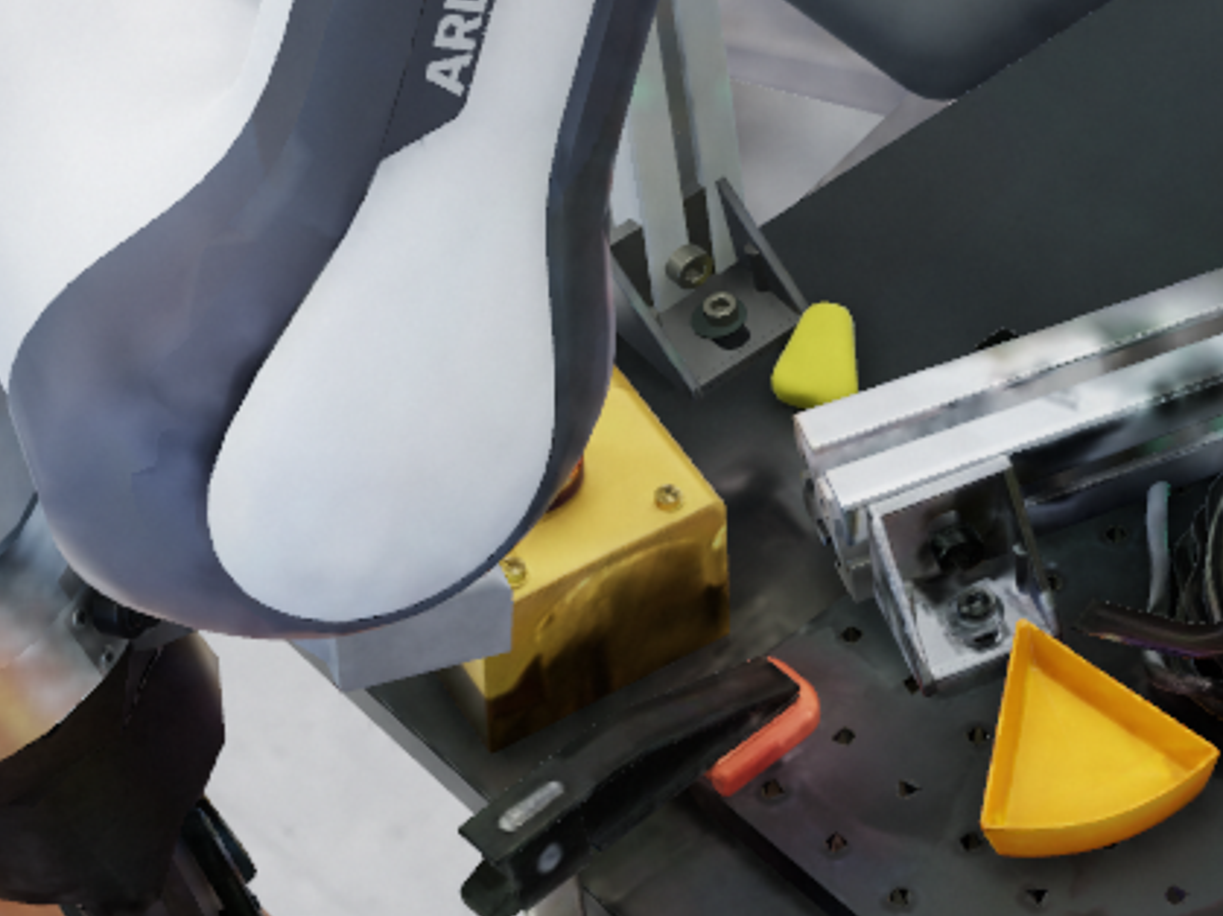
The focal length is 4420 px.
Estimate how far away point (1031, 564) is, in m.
1.19
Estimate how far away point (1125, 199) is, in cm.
133.7
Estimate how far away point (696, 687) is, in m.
1.17
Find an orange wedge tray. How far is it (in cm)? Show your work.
Pixel: (1090, 754)
Edges: (1009, 854), (1123, 685)
Span in pixels = √((1123 - 1009)² + (854 - 685)²) = 204 px
True span ≈ 5.6 cm
Depth = focal length · true span / span in pixels = 4420 · 5.6 / 204 = 121.3 cm
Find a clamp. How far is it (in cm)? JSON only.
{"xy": [623, 765], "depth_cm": 113.6}
